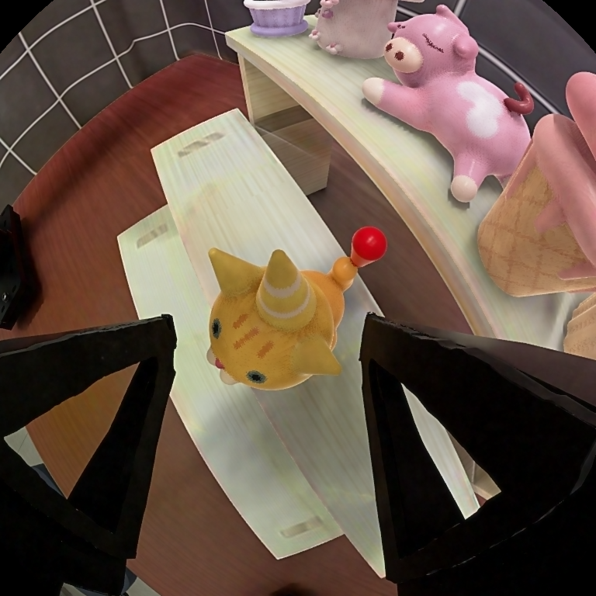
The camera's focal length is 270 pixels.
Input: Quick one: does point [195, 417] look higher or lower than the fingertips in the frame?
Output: In the frame, point [195, 417] appears lower than the fingertips.
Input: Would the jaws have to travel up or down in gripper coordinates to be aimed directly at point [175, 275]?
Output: In the tool frame, the vertical direction toward point [175, 275] is down.
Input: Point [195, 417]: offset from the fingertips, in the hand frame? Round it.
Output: Should be 6 centimetres left, 10 centimetres down and 4 centimetres forward.
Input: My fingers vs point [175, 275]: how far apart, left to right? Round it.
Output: Should be 8 centimetres left.
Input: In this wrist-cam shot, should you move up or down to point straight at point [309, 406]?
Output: Down, in its own frame.
